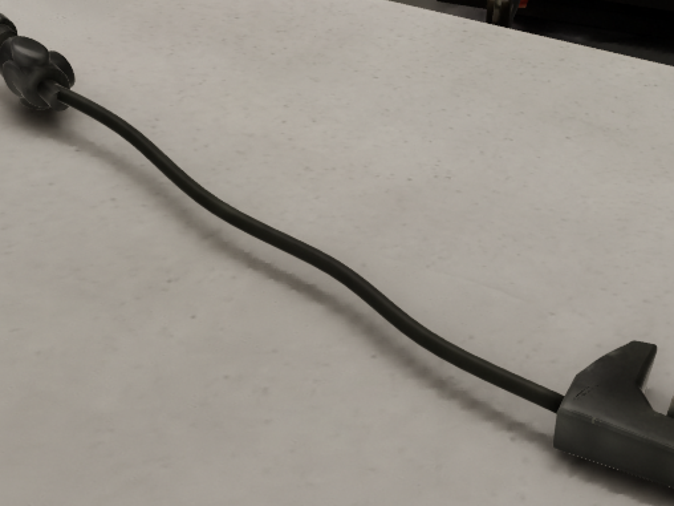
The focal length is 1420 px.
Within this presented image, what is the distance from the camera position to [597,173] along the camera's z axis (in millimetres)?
768

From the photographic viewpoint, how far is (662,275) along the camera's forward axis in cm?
69.6

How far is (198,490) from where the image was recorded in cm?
56.6

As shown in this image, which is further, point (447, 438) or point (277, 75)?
point (277, 75)

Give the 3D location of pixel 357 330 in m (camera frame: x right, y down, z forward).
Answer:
(0.009, 0.035, 0.652)

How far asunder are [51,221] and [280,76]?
19.1 cm

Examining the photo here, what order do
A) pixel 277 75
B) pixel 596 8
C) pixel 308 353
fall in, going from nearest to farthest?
pixel 308 353 < pixel 277 75 < pixel 596 8

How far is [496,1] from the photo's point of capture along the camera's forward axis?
0.96 metres

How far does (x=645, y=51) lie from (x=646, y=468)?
501 millimetres

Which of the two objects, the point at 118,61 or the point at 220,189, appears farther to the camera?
the point at 118,61

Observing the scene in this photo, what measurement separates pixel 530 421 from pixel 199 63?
34.5cm

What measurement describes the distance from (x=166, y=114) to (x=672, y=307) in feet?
0.99

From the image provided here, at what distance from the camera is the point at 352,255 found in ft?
2.29

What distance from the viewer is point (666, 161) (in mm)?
780

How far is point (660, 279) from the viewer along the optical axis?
27.28 inches

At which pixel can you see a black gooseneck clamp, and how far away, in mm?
(616, 404), 582 mm

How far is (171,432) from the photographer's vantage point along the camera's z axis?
592 millimetres

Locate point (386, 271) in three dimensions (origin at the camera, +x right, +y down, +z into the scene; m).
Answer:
(0.024, 0.009, 0.688)
